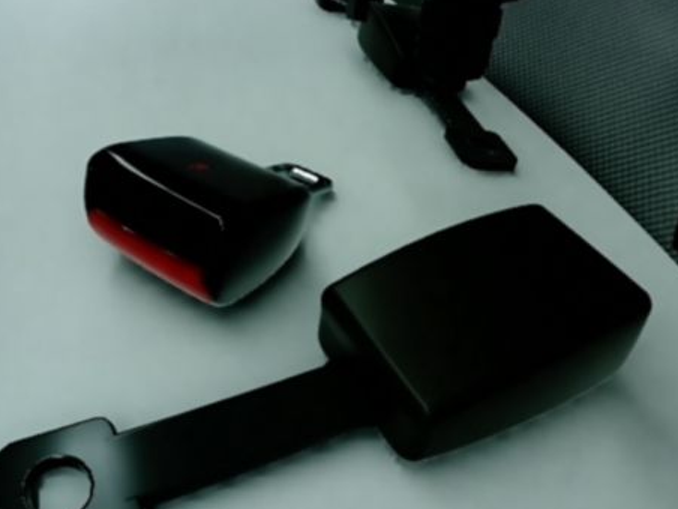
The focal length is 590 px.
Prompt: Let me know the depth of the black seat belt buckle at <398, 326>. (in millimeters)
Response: 125

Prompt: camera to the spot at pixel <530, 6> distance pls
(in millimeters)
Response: 393

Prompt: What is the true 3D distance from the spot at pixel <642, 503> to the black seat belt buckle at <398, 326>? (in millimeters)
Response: 75

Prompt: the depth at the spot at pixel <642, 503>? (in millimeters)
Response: 120

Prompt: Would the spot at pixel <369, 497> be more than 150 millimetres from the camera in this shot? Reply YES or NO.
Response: NO.

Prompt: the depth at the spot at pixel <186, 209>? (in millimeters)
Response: 133

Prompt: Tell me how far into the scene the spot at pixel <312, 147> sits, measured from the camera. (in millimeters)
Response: 239

